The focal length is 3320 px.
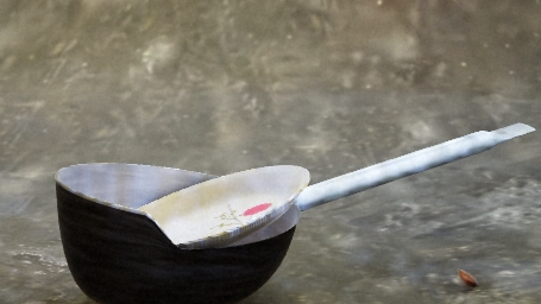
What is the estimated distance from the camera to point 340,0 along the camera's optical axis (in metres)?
3.69

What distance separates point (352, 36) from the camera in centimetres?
354.8

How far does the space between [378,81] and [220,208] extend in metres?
0.62

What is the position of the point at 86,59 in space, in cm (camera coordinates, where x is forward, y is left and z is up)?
(346.7, 19.3, 9.6)

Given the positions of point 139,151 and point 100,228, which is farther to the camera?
point 139,151

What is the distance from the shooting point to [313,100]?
130.44 inches

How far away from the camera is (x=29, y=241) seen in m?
2.90

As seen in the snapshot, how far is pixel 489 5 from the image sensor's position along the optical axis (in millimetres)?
3667

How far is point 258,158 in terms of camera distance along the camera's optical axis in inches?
123.09

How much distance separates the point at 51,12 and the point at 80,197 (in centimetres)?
101.1

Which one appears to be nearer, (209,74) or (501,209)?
(501,209)

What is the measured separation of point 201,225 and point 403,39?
32.41 inches

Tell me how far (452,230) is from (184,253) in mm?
353

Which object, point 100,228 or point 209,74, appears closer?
point 100,228

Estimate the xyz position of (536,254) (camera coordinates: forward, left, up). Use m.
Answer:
(2.849, -0.229, -0.088)

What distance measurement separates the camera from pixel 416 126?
3222mm

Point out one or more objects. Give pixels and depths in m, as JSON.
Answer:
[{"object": "black rounded container", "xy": [107, 229], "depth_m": 2.655}, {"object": "white flowered pan", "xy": [234, 203], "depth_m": 2.784}]

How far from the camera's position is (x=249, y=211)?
273.9cm
